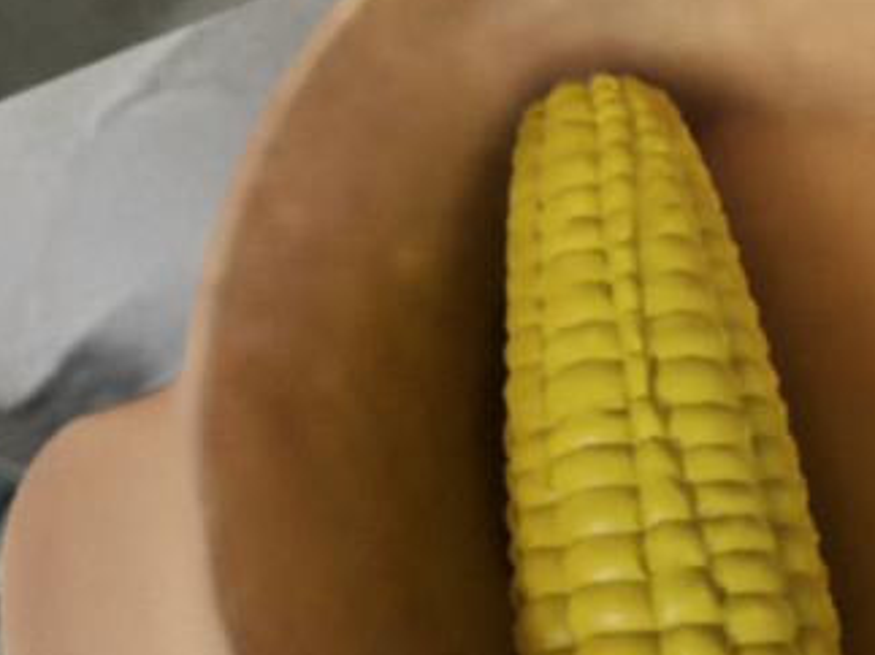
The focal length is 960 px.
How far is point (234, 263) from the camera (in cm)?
8.9
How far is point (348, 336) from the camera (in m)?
0.110
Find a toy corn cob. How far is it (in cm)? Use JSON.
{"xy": [659, 377], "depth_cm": 9.3}
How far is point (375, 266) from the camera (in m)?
0.114
